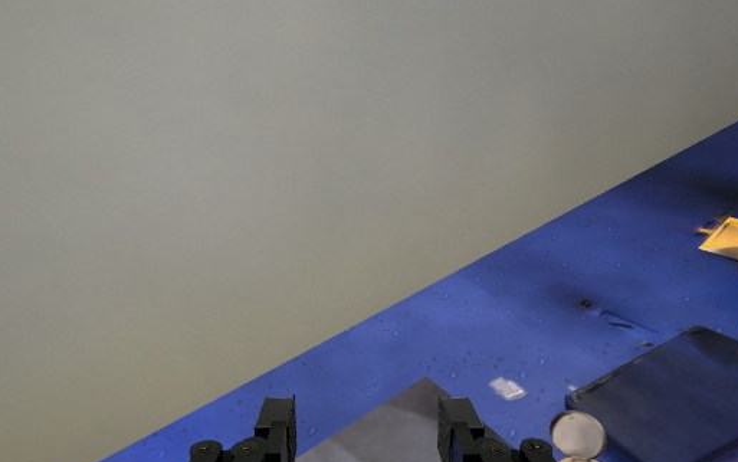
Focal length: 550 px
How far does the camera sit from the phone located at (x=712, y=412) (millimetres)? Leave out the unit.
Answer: 455
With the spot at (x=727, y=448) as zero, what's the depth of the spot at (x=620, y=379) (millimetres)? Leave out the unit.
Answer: 69
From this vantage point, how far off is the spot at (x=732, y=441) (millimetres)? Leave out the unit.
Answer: 431
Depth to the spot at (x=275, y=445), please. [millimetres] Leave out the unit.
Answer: 130
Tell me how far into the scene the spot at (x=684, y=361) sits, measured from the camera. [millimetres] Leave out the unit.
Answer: 507
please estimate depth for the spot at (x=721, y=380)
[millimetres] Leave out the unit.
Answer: 482
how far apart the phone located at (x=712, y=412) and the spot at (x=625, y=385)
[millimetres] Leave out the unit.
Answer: 66
